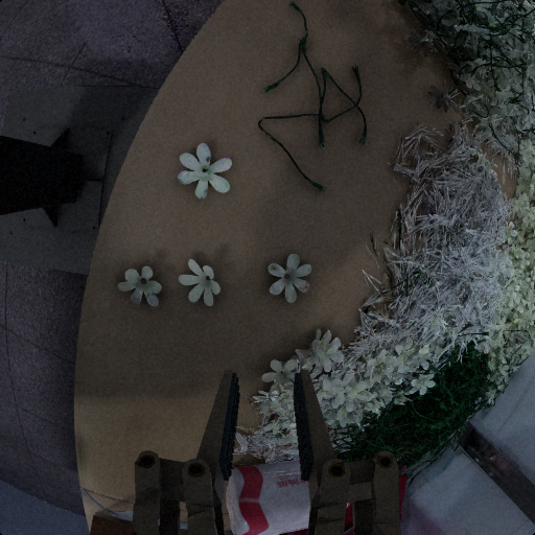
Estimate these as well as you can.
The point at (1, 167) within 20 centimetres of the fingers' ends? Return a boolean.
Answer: false
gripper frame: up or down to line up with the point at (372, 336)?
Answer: down
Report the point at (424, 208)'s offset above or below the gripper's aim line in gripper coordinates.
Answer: up 8.7 centimetres
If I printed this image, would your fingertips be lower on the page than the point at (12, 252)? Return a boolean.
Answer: true
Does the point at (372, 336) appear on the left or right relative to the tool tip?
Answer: right
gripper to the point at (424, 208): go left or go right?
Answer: right
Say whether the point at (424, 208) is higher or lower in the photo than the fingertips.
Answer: higher
